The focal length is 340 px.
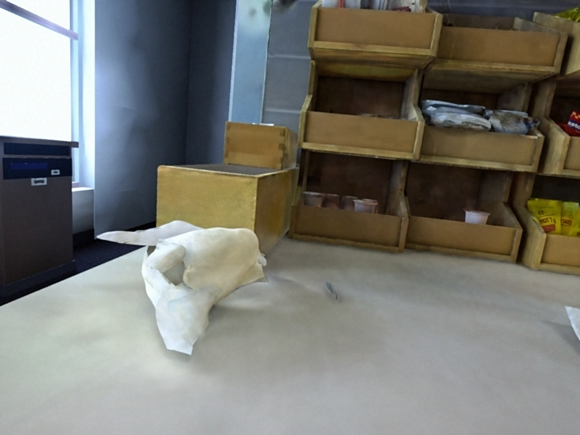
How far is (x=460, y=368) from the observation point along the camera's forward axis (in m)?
0.216

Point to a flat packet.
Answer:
[476,120]

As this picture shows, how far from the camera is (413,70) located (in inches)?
20.03

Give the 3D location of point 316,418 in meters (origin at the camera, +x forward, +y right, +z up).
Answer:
(0.162, 0.013, -0.095)

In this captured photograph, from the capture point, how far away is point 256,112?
0.699 meters

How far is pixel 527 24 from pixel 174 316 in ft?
2.130

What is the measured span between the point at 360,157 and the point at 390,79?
0.451ft

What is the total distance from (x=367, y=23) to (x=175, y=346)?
43.7cm

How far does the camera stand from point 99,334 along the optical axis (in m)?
0.212

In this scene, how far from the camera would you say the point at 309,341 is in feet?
0.750

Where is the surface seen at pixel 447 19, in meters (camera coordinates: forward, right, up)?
(0.586, 0.270, 0.338)

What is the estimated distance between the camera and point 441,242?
50.6cm

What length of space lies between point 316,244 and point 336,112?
0.847ft

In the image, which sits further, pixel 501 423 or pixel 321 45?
pixel 321 45

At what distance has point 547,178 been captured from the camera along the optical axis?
0.585 m

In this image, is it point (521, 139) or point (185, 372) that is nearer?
point (185, 372)

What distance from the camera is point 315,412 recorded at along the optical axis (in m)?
0.166

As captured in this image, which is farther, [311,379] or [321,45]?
[321,45]
